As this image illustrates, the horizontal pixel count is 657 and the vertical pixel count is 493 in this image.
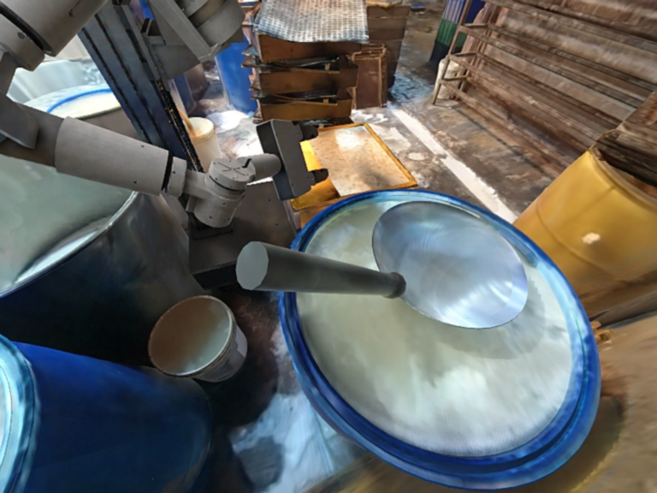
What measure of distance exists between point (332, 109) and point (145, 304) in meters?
1.404

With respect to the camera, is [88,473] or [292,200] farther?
[292,200]

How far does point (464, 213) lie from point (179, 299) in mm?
1194

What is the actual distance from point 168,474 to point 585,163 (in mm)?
1738

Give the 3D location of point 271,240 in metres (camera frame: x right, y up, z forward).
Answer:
(-0.278, 0.031, 1.171)

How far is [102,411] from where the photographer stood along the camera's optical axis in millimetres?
488

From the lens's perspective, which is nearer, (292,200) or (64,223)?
(292,200)

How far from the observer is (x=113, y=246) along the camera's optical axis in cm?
73.8

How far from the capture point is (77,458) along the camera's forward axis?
0.403 meters

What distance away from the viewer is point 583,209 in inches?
35.94

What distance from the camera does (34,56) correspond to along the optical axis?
24.2 centimetres

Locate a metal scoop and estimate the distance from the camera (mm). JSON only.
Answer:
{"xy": [409, 257], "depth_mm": 514}

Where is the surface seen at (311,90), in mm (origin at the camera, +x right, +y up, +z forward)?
(-95, 891, 1368)

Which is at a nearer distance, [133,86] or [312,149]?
[133,86]

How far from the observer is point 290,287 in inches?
7.57

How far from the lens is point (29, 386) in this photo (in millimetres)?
370

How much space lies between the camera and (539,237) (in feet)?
3.572

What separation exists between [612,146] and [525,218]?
425 millimetres

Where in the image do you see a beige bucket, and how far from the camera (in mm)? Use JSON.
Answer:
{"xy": [176, 343], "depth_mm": 922}
